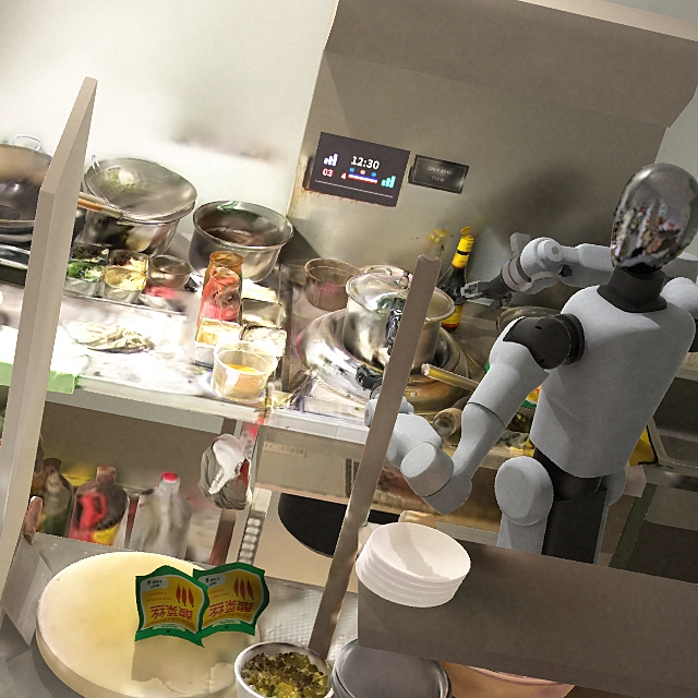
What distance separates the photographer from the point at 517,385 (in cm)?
302.4

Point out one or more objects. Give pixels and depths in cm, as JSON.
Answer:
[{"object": "food packets", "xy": [176, 591], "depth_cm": 268.0}, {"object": "bag", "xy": [232, 468], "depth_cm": 367.7}]

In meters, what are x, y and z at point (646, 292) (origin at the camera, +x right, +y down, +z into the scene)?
(0.585, -0.111, 3.140)

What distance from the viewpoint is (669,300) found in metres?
3.23

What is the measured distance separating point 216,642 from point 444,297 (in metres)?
1.45

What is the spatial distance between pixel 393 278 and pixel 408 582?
159.9cm

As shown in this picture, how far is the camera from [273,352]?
3785 mm

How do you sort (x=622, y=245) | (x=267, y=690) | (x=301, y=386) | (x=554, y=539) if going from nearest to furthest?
(x=267, y=690) → (x=622, y=245) → (x=554, y=539) → (x=301, y=386)

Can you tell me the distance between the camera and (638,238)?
3.07 m

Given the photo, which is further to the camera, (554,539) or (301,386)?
(301,386)

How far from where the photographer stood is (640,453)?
148.78 inches

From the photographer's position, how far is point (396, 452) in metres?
3.10

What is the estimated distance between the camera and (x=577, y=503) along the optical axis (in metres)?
3.36

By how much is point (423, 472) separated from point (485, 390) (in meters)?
0.21

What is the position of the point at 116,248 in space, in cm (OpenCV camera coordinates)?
(-58.8, -25.5, 402.7)

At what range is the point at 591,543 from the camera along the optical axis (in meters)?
3.44

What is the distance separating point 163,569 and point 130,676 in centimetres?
18.1

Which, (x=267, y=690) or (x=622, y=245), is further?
(x=622, y=245)
